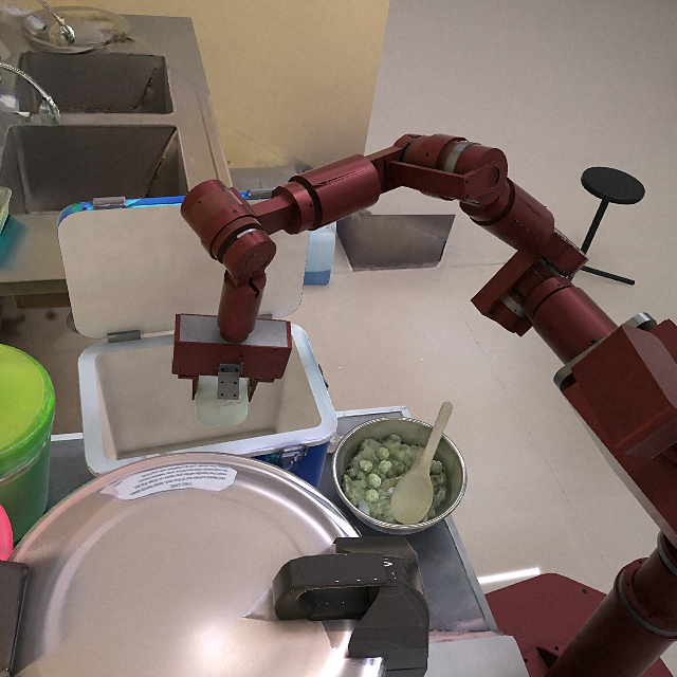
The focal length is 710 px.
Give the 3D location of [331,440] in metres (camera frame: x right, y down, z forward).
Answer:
(-0.012, 0.176, 1.223)

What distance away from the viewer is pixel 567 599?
1.763 m

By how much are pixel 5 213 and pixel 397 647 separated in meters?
1.340

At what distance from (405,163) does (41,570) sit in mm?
596

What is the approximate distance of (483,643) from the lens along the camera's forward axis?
1002mm

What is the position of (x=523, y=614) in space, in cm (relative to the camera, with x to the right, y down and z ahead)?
(44.6, 66.6, 171.8)

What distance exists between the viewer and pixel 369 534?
44.71 inches

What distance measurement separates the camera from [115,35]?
7.756 ft

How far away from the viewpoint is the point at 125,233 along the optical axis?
0.891 m

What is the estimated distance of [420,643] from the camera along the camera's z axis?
25.84 inches

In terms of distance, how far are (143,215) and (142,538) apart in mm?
394

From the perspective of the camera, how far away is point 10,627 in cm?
62.3

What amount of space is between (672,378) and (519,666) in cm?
51.8

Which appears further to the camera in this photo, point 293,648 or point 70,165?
point 70,165

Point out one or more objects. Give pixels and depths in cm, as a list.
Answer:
- steel bowl (447, 452): 117.9 cm
- cream rice paddle (407, 490): 114.3 cm

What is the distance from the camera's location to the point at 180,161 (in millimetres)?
1986

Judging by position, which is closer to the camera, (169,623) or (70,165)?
(169,623)

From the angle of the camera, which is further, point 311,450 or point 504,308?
point 504,308
